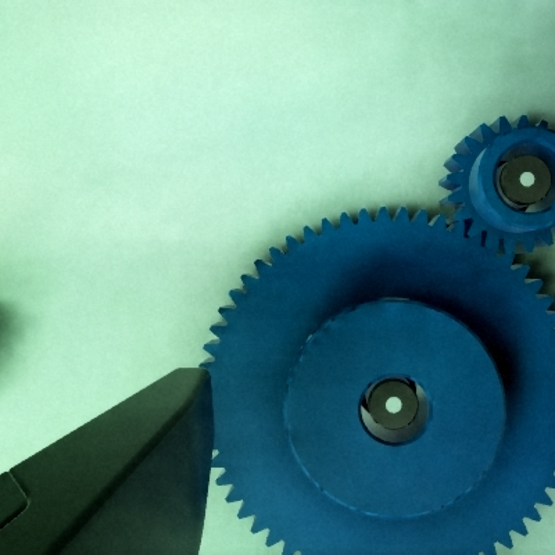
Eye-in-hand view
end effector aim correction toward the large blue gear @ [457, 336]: right 10 mm, up 1 mm
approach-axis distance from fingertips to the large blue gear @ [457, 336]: 20 mm
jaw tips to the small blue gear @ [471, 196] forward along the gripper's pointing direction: 36 mm
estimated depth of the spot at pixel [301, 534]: 138 mm
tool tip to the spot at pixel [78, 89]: 81 mm
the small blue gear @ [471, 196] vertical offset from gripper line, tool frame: up 18 mm
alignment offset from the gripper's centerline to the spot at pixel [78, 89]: left 52 mm, up 32 mm
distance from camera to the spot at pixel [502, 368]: 137 mm
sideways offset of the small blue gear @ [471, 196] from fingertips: right 14 mm
